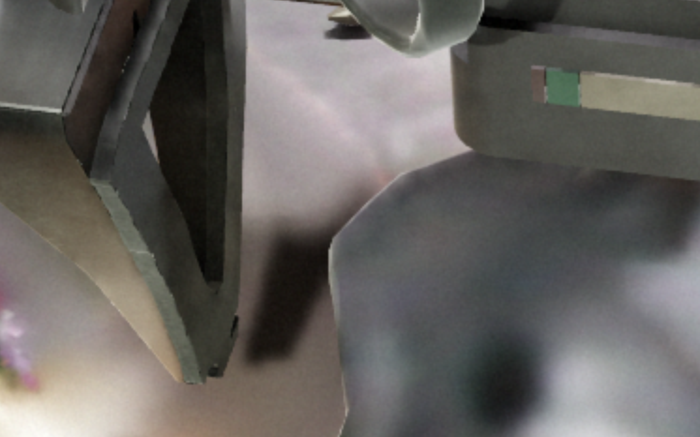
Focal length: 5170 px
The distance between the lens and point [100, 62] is 602 mm.
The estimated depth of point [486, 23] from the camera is 565 mm.
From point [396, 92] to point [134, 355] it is 59 mm.
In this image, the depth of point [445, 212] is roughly 669 mm.
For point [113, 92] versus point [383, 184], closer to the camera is point [113, 92].
